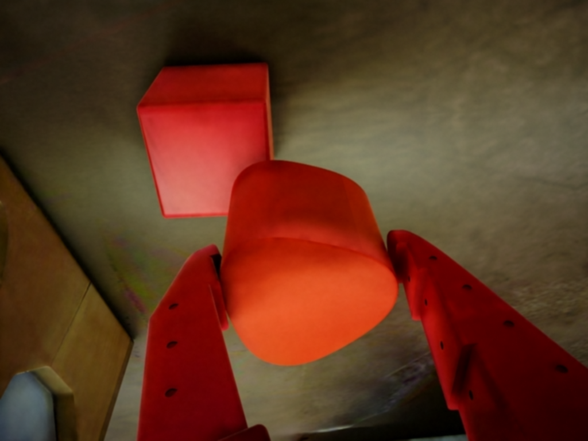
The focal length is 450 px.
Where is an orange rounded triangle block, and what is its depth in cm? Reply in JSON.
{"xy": [283, 290], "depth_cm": 9.3}
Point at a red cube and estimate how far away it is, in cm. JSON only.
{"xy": [176, 118], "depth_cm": 12.6}
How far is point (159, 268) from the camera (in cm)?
20.6
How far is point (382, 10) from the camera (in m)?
0.148
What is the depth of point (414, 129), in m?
0.172
